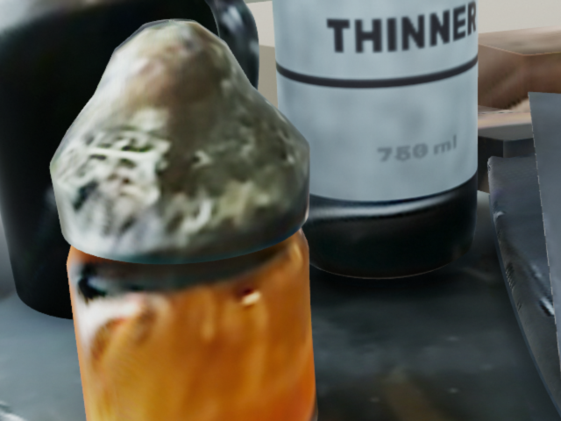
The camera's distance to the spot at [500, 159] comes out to 17in.
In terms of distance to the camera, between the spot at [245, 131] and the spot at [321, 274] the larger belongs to the spot at [321, 274].
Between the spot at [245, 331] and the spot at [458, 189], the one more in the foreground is the spot at [245, 331].
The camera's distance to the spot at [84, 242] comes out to 10in.
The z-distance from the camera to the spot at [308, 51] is 14in.
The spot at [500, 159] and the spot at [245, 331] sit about 8in from each other.
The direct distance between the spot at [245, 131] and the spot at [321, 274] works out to 5in.
